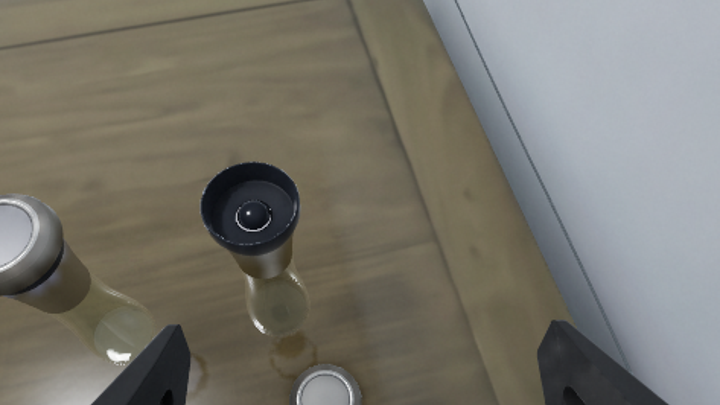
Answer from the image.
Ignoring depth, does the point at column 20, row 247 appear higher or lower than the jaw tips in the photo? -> higher
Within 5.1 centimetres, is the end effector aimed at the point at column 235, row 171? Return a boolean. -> false
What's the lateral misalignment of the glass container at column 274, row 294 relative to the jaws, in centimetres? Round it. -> left: 5
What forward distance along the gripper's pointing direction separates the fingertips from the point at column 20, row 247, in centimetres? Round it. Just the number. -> 13
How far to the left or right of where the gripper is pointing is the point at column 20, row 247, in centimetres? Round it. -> left: 18
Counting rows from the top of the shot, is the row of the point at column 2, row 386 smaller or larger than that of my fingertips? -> larger
